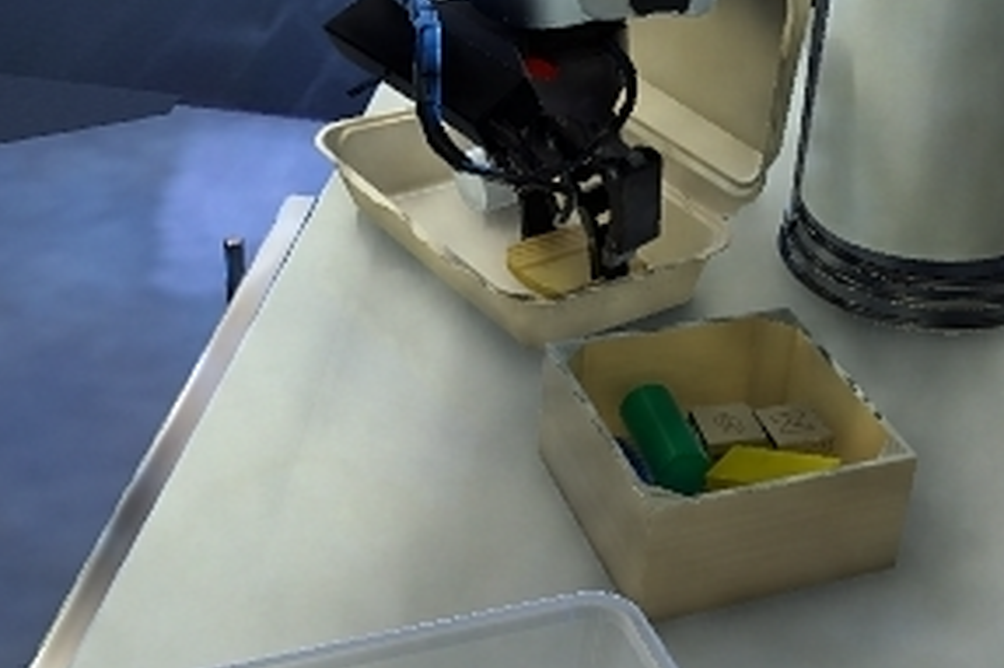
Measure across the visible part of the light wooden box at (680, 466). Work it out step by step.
True size ~ 15.7 cm
Edge pixels: (560, 491), (891, 425)
Size in the image = sqrt((891 - 560)**2 + (491 - 425)**2) = 338 px
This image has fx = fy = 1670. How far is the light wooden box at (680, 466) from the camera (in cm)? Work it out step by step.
Depth = focal length * true size / size in the image = 1670 * 15.7 / 338 = 77.6 cm
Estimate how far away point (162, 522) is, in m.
0.74
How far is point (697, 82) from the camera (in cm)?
98.5
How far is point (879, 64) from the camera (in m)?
0.90
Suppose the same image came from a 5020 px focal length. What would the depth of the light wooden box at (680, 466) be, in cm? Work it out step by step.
Depth = focal length * true size / size in the image = 5020 * 15.7 / 338 = 233.2 cm
